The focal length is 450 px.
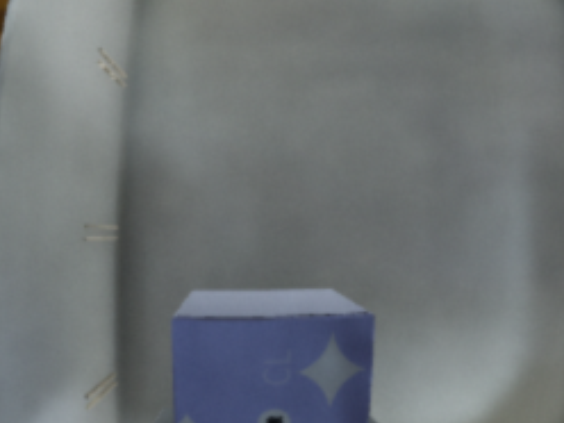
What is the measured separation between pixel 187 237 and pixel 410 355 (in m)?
0.103

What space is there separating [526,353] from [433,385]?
5.0 cm

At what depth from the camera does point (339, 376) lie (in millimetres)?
73

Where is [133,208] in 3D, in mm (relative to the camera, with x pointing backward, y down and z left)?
(-166, -1, 58)

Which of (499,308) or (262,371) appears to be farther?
(499,308)

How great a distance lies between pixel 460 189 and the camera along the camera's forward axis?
0.179 metres

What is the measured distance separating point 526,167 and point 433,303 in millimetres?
76

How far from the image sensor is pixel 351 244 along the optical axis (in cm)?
17.4

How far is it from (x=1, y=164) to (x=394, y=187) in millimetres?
142

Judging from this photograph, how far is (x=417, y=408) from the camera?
173mm

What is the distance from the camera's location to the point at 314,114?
0.175m

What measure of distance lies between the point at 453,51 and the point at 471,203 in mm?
68

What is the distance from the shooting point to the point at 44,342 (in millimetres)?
102

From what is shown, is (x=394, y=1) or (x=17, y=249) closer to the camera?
(x=17, y=249)

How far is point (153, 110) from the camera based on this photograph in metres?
0.169

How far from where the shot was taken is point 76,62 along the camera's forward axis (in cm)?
11.6

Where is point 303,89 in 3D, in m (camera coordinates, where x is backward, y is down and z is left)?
(-0.175, -0.049, -0.009)

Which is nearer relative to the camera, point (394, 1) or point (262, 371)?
point (262, 371)

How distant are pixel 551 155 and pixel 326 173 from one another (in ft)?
0.369

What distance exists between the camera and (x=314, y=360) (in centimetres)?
7.3

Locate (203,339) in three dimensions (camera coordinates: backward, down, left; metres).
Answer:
(-0.071, 0.021, 0.013)
